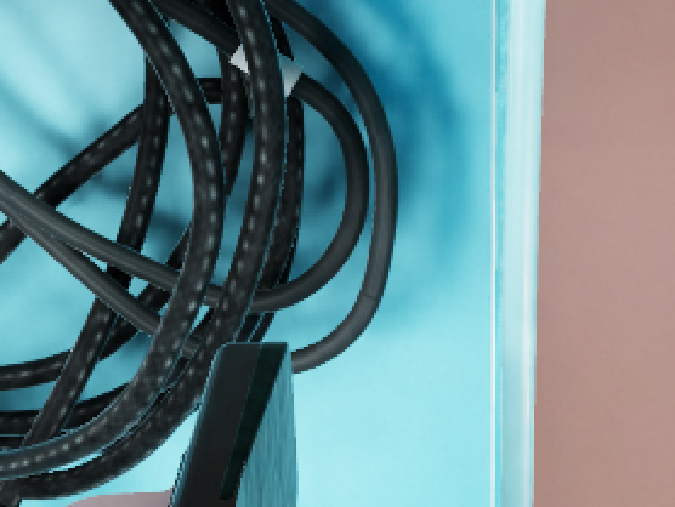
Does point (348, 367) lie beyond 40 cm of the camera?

No.

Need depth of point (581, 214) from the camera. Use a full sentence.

From the viewpoint of this photo, point (581, 214) is 24.8 cm away.

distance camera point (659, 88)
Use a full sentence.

Relative to the camera, point (659, 88) sits at a depth of 23.6 cm.

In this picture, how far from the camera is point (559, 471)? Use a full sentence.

The distance between the lens and point (559, 471) is 26.8 cm.

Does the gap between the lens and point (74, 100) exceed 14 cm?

Yes.

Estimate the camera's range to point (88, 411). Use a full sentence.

From the lens, point (88, 411) is about 26.5 cm away.

